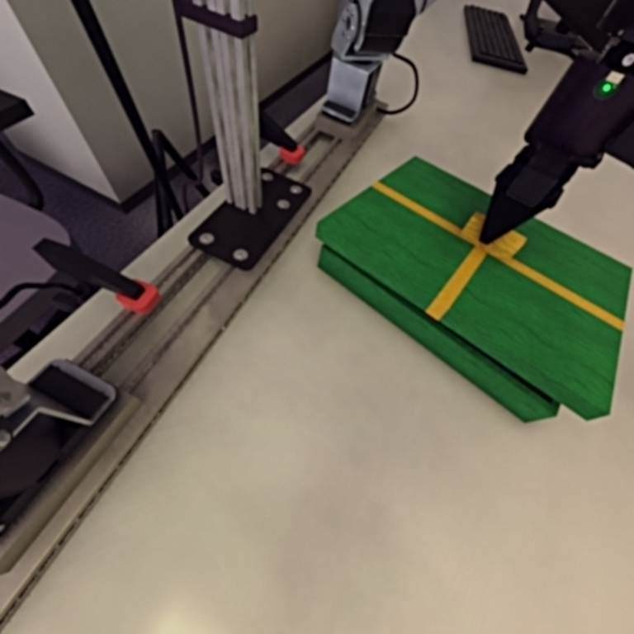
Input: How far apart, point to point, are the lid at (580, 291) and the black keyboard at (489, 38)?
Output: 38.0 inches
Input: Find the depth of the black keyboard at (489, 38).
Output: 32.6 inches
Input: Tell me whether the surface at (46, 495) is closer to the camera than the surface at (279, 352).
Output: yes
